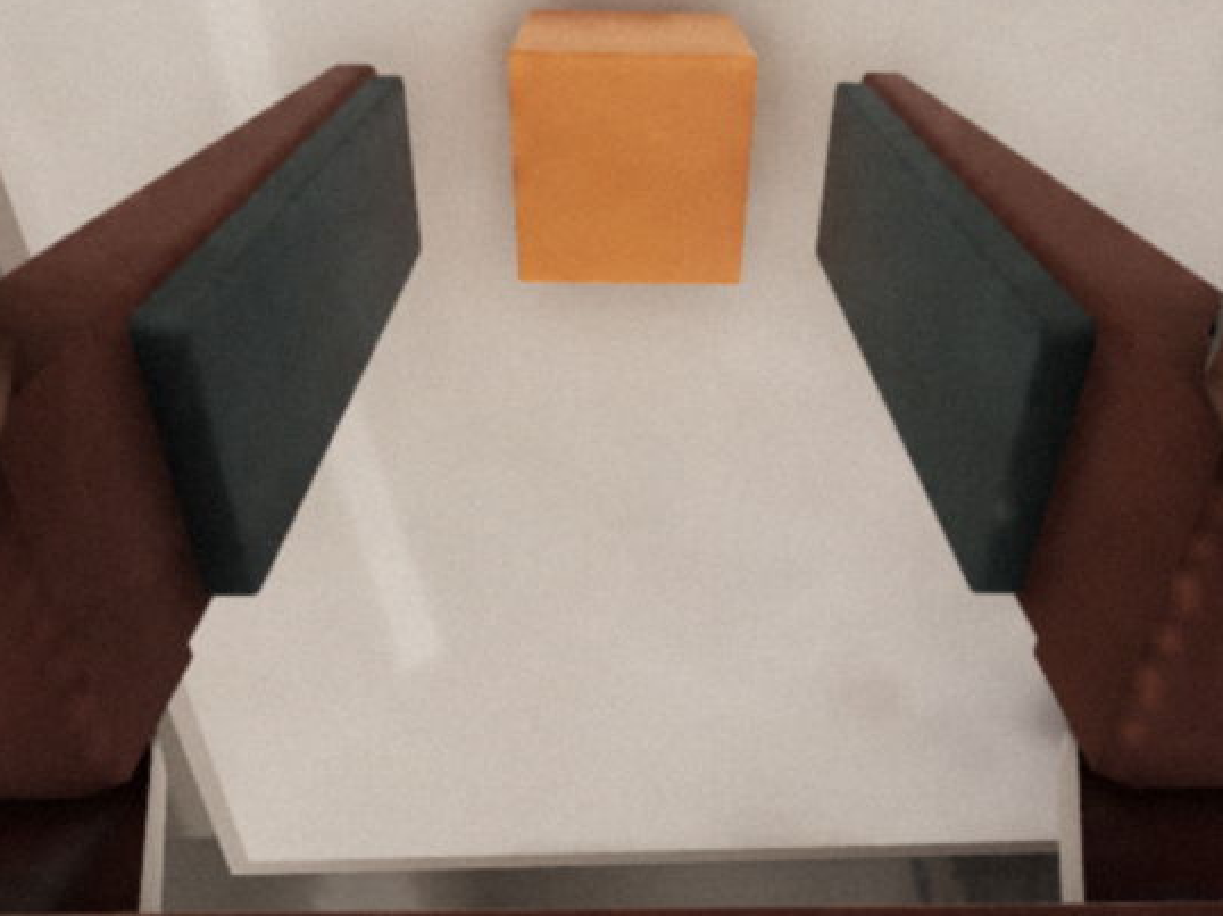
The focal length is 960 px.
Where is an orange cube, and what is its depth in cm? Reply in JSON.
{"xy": [639, 173], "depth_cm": 11.2}
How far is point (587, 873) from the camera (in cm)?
23.2
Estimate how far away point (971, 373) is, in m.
0.062
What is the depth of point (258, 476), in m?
0.060
